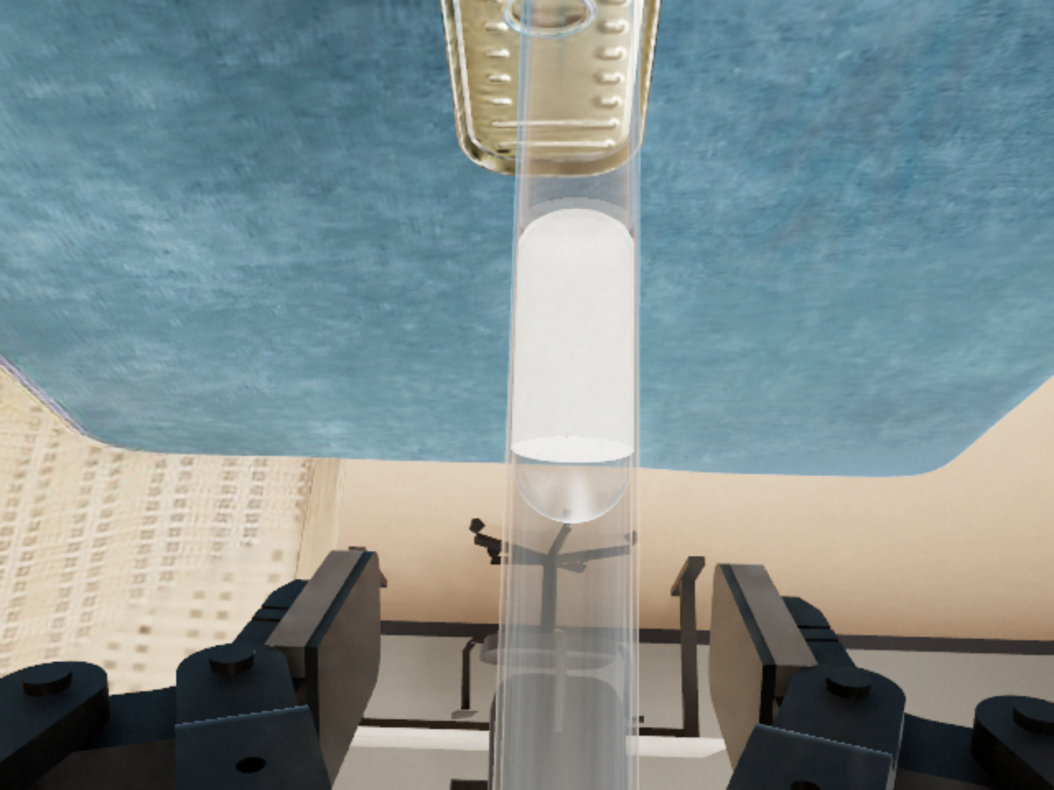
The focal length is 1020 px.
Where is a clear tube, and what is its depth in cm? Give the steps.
Pixel: (568, 371)
Edge pixels: (507, 394), (638, 395)
Apparent span = √((638 - 507)² + (395 - 394)²) = 131 px
Actual span ≈ 2.0 cm
Distance = focal length · actual span / apparent span = 1020 · 2.0 / 131 = 15.6 cm
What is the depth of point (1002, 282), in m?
0.547
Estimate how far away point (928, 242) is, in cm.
51.3
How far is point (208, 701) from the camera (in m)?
0.107
